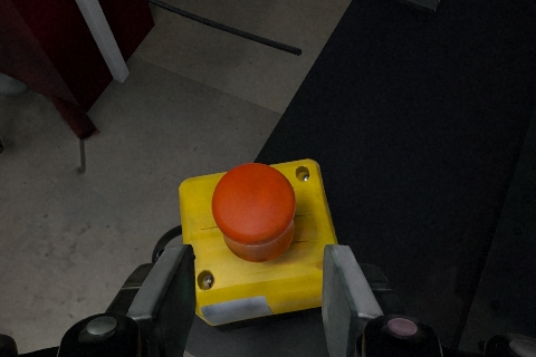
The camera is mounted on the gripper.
how far is point (499, 27) in front of gripper along the direction its pointing
A: 27 centimeters B: 264 centimeters C: 124 centimeters D: 58 centimeters
A

To point the jaws dead-on at point (499, 27), how much should they move horizontally and vertically in the gripper frame?
A: left 19 centimeters / down 9 centimeters B: left 19 centimeters / up 9 centimeters C: right 19 centimeters / down 9 centimeters D: right 19 centimeters / up 9 centimeters
D

left or right of the gripper, point (438, 216)?
A: left B: right
B

